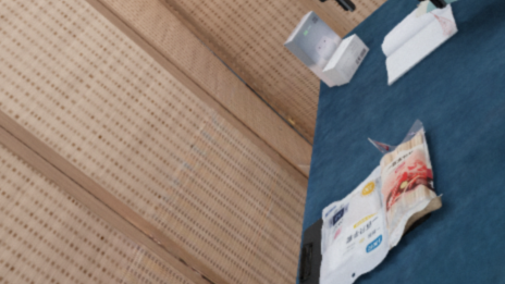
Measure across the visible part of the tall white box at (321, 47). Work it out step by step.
True size ≈ 12.4 cm
Opposite edges: (306, 65), (335, 33)
Apparent size = √((335 − 306)² + (65 − 33)²) = 43 px
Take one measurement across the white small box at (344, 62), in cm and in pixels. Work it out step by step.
True size ≈ 14.1 cm
Opposite edges: (332, 81), (360, 40)
Apparent size = √((360 − 332)² + (81 − 40)²) = 50 px
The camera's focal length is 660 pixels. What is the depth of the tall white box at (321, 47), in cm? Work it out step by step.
Depth = focal length × true size / apparent size = 660 × 12.4 / 43 = 190.3 cm
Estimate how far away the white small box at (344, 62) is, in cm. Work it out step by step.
Depth = focal length × true size / apparent size = 660 × 14.1 / 50 = 186.1 cm
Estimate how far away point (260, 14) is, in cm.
249.8
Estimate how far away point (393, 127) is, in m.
1.428
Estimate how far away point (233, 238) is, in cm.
195.2
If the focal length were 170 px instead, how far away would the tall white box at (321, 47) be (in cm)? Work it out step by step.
Depth = focal length × true size / apparent size = 170 × 12.4 / 43 = 49.0 cm
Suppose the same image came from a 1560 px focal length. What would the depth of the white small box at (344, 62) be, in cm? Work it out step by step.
Depth = focal length × true size / apparent size = 1560 × 14.1 / 50 = 439.9 cm
